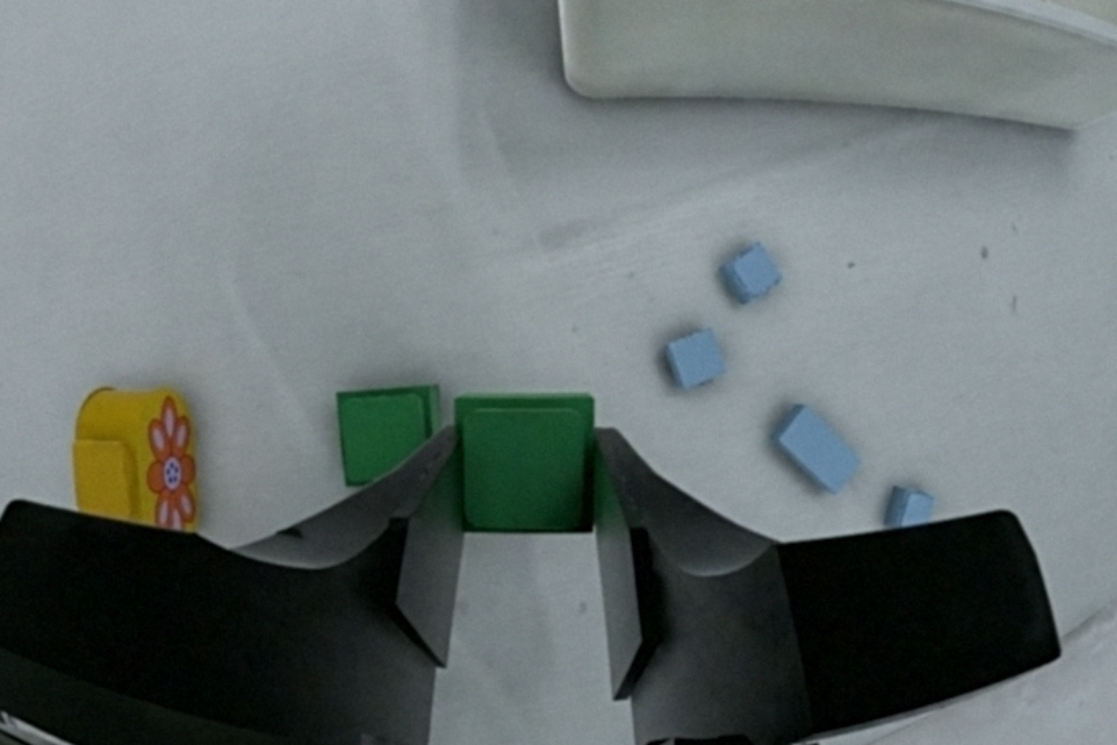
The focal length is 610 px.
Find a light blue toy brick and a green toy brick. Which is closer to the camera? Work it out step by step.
Light blue toy brick: at (748, 276), depth ≈ 19.9 cm
Green toy brick: at (522, 452), depth ≈ 13.1 cm
Compare the depths: 13.1 < 19.9
Answer: green toy brick
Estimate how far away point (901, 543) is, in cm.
3.3
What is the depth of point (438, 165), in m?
0.22
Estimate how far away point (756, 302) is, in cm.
21.0
